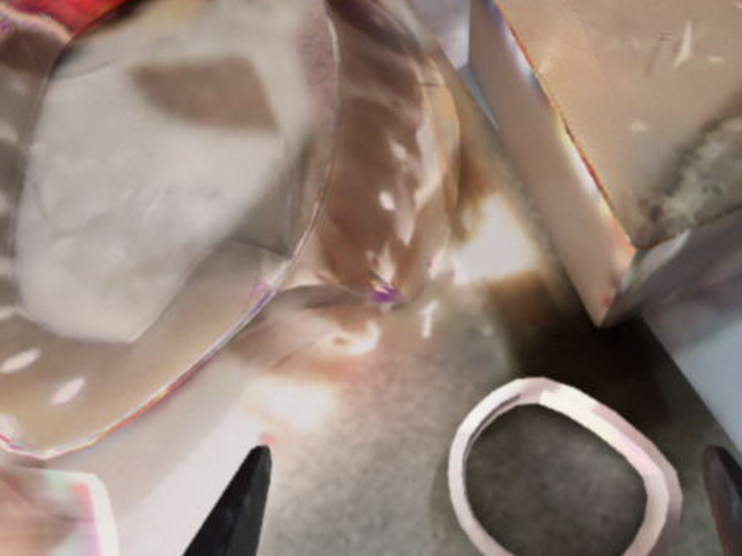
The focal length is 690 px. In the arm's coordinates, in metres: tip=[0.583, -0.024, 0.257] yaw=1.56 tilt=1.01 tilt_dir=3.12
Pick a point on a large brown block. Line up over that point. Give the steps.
Large brown block: at (714, 14)
Going straight down, the gripper lands at: (448, 489)
Gap right in the picture ≈ 0.123 m
Gap up in the picture ≈ 0.204 m
Picture right, in the arm's axes = (cos(yaw), sin(yaw)) = (cos(1.56), sin(1.56)) = (0.011, 1.000)
Picture up, in the arm's axes = (-sin(yaw), cos(yaw)) = (-1.000, 0.011)
Move = gap right · picture right + gap up · picture up = 0.123 · (0.011, 1.000) + 0.204 · (-1.000, 0.011) = (-0.203, 0.125) m
Target = tip + move = (0.583, -0.024) + (-0.203, 0.125) = (0.380, 0.101) m
Length of the move = √((-0.203)² + 0.125²) = 0.238 m
Already lined up (within 0.02 m)? 0.238 ≥ 0.02, so no
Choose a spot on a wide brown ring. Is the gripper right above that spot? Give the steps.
Wide brown ring: at (374, 179)
Going straight down, the gripper lands at: (448, 489)
Gap right in the picture ≈ -0.037 m
Gap up in the picture ≈ 0.137 m
Picture right, in the arm's axes = (cos(yaw), sin(yaw)) = (cos(1.56), sin(1.56)) = (0.011, 1.000)
Picture up, in the arm's axes = (-sin(yaw), cos(yaw)) = (-1.000, 0.011)
Move = gap right · picture right + gap up · picture up = -0.037 · (0.011, 1.000) + 0.137 · (-1.000, 0.011) = (-0.137, -0.035) m
Target = tip + move = (0.583, -0.024) + (-0.137, -0.035) = (0.446, -0.059) m
Length of the move = √((-0.137)² + (-0.035)²) = 0.141 m
Lined up (within 0.02 m)? 0.141 ≥ 0.02, so no
